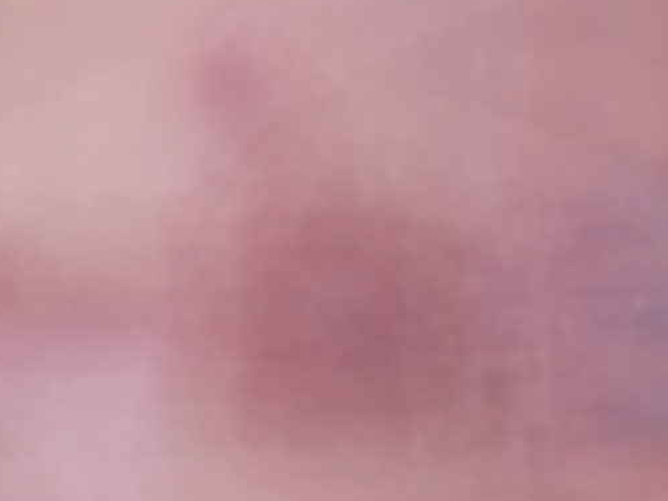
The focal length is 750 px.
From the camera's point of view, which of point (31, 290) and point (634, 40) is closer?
point (31, 290)

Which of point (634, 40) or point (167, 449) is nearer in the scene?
point (167, 449)

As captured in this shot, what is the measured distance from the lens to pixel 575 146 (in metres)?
0.183

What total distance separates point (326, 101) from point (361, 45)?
16mm

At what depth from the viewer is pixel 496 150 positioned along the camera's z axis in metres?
0.181

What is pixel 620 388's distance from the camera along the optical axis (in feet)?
0.589

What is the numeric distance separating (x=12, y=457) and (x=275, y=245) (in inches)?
2.95

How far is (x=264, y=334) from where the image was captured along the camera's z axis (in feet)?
0.562

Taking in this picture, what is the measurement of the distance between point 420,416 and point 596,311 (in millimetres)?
49

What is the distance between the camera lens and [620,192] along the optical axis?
0.184 meters

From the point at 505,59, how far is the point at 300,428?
100 millimetres

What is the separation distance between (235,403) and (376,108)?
0.249ft

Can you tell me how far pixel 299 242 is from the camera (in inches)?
6.85

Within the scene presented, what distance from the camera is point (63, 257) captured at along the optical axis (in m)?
0.168

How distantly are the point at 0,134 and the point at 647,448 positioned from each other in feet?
0.545

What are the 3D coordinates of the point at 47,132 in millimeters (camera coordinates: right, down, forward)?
(-65, -27, 170)

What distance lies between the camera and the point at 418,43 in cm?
18.1

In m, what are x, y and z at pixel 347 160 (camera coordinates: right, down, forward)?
(0.003, -0.021, 0.177)

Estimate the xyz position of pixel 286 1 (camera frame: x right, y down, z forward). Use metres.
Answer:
(-0.011, -0.058, 0.178)

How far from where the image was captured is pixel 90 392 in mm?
166
